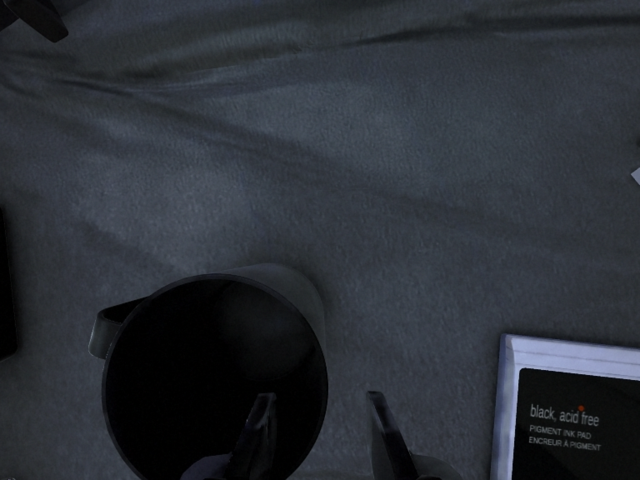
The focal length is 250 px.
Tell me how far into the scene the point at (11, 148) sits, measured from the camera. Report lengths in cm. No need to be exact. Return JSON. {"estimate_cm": 20}
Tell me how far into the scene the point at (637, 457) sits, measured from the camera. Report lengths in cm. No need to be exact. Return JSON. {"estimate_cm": 17}
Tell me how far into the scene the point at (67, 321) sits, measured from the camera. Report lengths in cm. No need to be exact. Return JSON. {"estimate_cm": 19}
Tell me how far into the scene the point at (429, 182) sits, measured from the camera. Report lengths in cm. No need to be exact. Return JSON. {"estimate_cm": 19}
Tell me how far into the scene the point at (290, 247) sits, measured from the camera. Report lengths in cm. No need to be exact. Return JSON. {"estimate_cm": 20}
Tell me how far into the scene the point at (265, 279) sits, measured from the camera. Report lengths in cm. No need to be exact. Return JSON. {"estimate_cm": 10}
